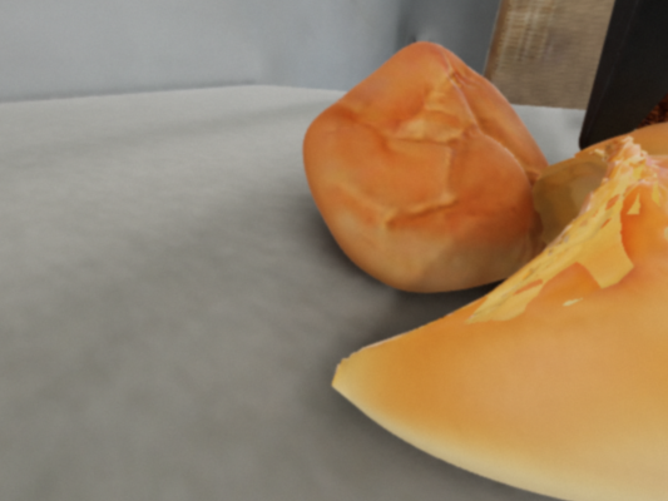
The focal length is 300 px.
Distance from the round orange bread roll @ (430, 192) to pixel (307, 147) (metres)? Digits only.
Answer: 0.034
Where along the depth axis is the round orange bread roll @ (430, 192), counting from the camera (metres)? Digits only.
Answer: 0.070
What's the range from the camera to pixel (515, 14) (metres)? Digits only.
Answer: 0.697
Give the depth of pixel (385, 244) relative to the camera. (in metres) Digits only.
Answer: 0.071
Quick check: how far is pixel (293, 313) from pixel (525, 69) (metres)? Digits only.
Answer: 0.960
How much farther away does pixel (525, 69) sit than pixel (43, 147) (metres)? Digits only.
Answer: 0.555
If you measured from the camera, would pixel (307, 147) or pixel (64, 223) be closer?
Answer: pixel (307, 147)
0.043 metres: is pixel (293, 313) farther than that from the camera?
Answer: yep
